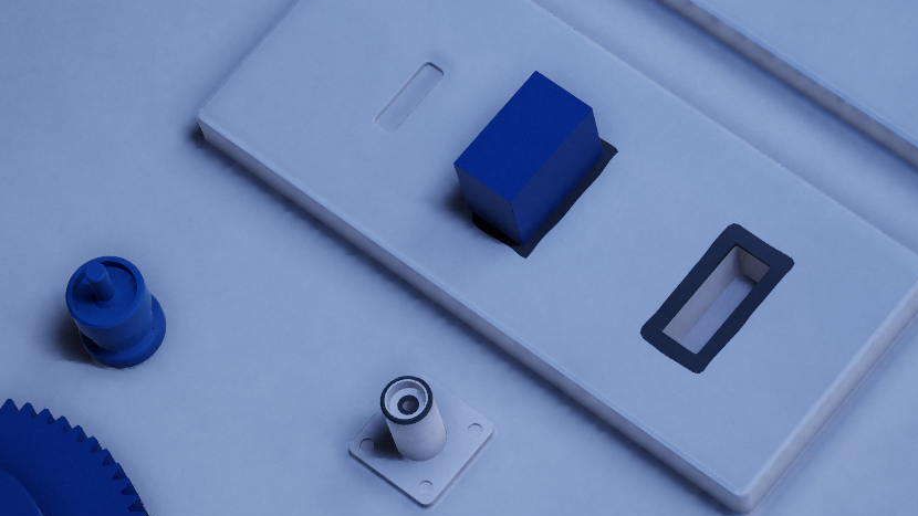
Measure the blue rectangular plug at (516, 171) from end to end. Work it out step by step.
Actual span ≈ 2.6 cm
Endpoints: (478, 215), (580, 99)
Span in pixels = √((580 - 478)² + (215 - 99)²) = 154 px
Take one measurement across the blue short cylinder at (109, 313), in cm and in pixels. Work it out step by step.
Actual span ≈ 1.3 cm
Endpoints: (78, 330), (151, 293)
Span in pixels = √((151 - 78)² + (330 - 293)²) = 82 px
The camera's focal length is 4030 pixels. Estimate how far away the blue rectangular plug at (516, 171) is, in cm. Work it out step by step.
Depth = focal length · actual span / span in pixels = 4030 · 2.6 / 154 = 68.0 cm
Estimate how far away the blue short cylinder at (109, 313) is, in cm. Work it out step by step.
Depth = focal length · actual span / span in pixels = 4030 · 1.3 / 82 = 63.9 cm
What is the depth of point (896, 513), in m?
0.631
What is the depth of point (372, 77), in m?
0.668
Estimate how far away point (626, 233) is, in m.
0.649
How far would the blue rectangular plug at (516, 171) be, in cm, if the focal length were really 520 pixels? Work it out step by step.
Depth = focal length · actual span / span in pixels = 520 · 2.6 / 154 = 8.8 cm
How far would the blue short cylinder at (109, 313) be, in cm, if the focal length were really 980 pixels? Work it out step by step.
Depth = focal length · actual span / span in pixels = 980 · 1.3 / 82 = 15.5 cm
